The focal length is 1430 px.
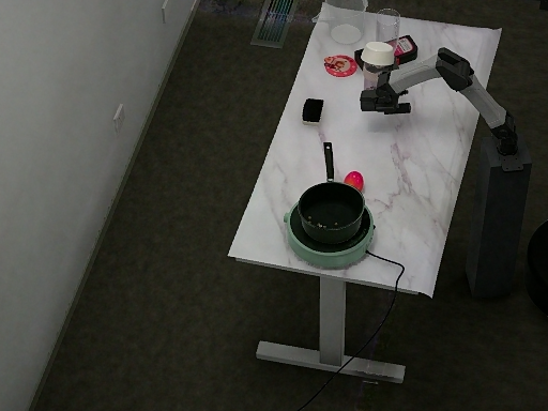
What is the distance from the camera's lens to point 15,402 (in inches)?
189.26

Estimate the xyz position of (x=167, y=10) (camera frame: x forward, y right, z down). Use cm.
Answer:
(590.1, -44.0, -80.8)

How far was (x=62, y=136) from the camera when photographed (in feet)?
15.934

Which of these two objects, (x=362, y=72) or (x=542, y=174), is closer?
(x=362, y=72)

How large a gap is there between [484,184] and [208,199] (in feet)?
4.059

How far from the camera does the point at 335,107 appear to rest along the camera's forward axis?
4.950 meters

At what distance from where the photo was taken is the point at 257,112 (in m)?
5.957

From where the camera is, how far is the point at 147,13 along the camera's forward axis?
5.648m

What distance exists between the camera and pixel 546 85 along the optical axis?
603.5cm

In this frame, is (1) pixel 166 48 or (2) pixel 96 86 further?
(1) pixel 166 48

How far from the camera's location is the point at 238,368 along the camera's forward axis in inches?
200.25

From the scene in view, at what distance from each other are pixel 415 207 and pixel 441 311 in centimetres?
73.5

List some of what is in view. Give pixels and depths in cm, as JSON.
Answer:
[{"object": "black saucepan", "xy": [332, 209], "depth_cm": 454.1}, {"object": "white bowl", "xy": [375, 57], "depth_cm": 477.5}, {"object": "green electric cooker", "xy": [321, 255], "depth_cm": 442.7}, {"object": "red round coaster", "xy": [346, 63], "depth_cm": 509.4}, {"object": "translucent plastic measuring jug", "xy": [344, 20], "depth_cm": 506.2}]

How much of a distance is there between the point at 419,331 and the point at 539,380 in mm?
467

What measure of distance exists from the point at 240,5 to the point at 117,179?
4.050 ft

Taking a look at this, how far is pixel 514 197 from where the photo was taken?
15.999 ft

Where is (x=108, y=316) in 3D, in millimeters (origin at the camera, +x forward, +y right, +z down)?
(5256, -609, 408)
